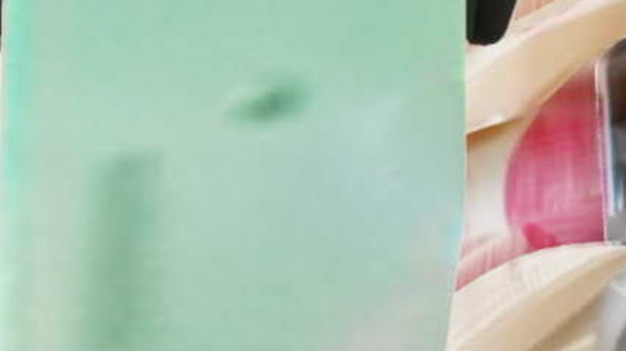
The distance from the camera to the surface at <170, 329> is 9cm.
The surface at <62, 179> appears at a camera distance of 10cm.
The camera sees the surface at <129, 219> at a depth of 9cm.
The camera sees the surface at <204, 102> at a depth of 10cm.
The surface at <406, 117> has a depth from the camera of 10cm.
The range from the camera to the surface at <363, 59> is 10cm.
